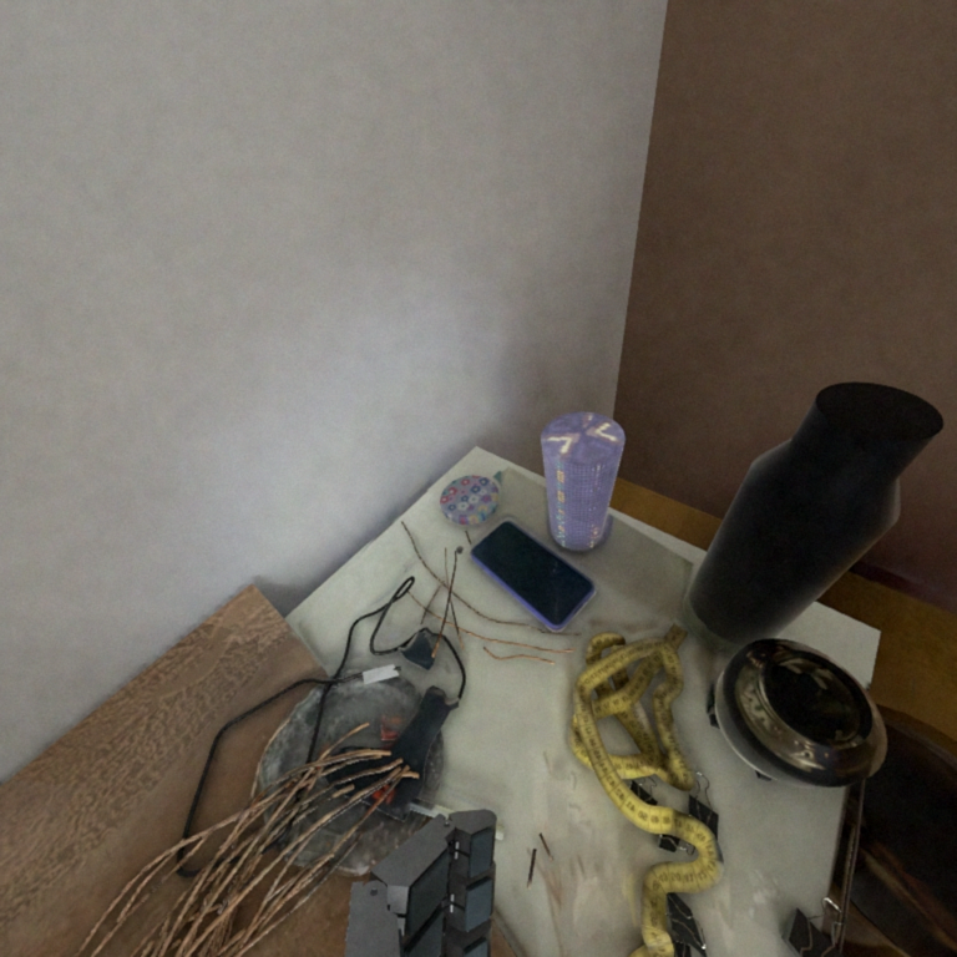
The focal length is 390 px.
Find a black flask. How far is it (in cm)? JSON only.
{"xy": [779, 512], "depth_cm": 27.3}
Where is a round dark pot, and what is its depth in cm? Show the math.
Location: (759, 702)
Edges: (747, 763), (850, 672)
Span in pixels = √((850 - 747)² + (763 - 672)²) = 137 px
Actual span ≈ 10.7 cm
Distance = focal length × actual span / span in pixels = 390 × 10.7 / 137 = 30.5 cm
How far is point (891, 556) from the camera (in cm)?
102.1
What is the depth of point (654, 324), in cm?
104.4
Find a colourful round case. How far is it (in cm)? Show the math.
Location: (474, 501)
Edges: (440, 499), (499, 499)
Span in pixels = 499 - 440 = 59 px
Actual span ≈ 9.3 cm
Distance = focal length × actual span / span in pixels = 390 × 9.3 / 59 = 61.5 cm
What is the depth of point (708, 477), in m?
1.236
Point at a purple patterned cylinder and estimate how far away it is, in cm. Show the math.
Location: (577, 511)
Edges: (544, 471), (612, 488)
Span in pixels = √((612 - 544)² + (488 - 471)²) = 70 px
Actual span ≈ 8.0 cm
Distance = focal length × actual span / span in pixels = 390 × 8.0 / 70 = 44.6 cm
